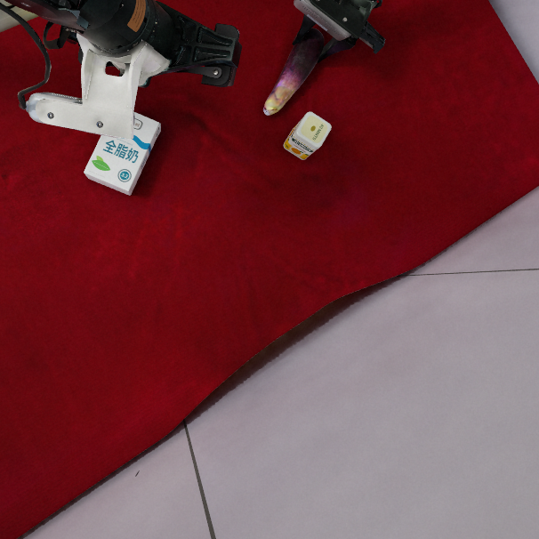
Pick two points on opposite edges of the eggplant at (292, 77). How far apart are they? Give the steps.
Real span ~ 14.7 cm
Edge pixels: (275, 112), (317, 30)
Apparent span = sqrt((317 - 275)**2 + (112 - 30)**2) = 92 px
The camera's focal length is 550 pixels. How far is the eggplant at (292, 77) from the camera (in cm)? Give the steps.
Distance = focal length * real span / apparent span = 550 * 14.7 / 92 = 87.9 cm
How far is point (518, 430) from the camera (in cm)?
34.1
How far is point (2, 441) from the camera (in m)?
0.72
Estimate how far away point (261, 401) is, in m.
0.69
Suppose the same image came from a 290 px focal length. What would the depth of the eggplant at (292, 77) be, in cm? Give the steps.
Distance = focal length * real span / apparent span = 290 * 14.7 / 92 = 46.3 cm
